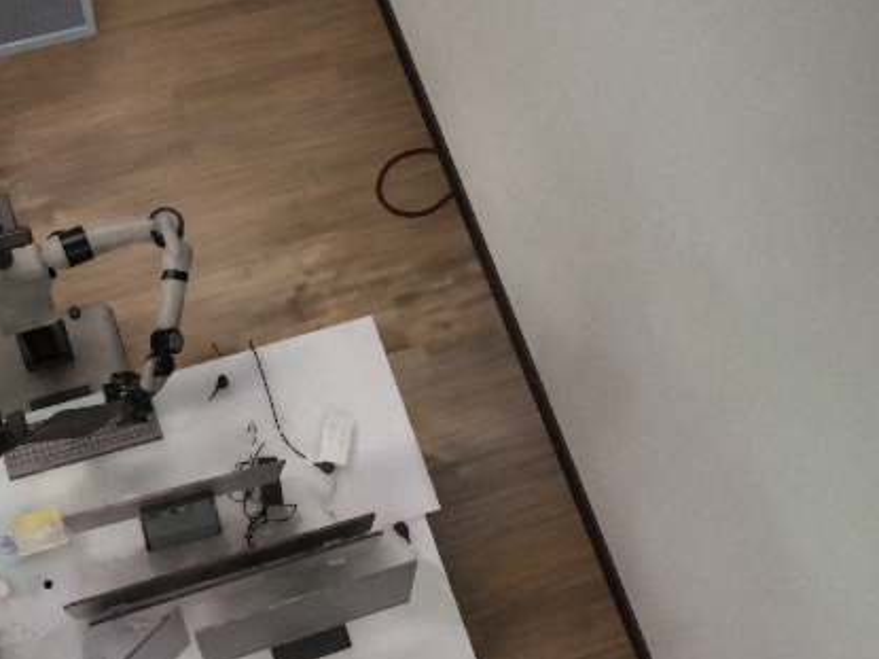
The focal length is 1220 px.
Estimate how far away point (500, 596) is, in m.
4.15
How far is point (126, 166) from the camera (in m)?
4.47
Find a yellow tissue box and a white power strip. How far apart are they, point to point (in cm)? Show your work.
Yellow tissue box: at (45, 524), depth: about 324.6 cm
White power strip: at (337, 443), depth: about 342.1 cm
Gap across the image: about 80.2 cm
Depth gap = 342.1 - 324.6 = 17.5 cm
Straight-line distance = sqrt(gap across the image^2 + depth gap^2) = sqrt(80.2^2 + 17.5^2) = 82.1 cm
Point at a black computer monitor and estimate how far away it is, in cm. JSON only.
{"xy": [164, 524], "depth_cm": 314.8}
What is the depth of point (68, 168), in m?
4.45
